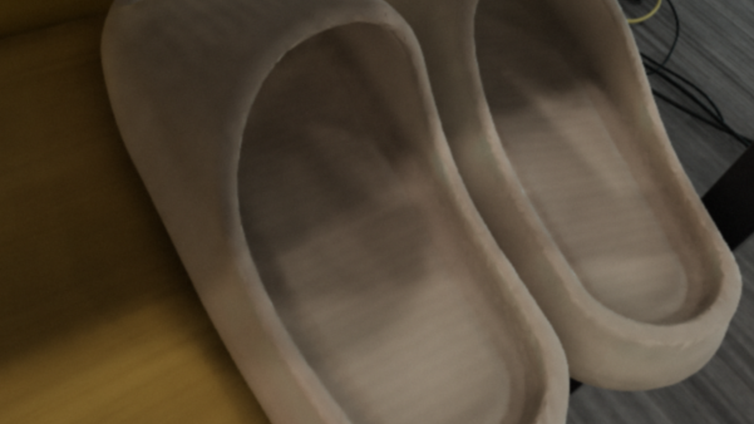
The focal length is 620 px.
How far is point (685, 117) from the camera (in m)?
0.832
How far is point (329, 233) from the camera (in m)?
0.231
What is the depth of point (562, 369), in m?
0.200
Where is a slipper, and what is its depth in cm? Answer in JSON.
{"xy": [264, 55], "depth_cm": 20.0}
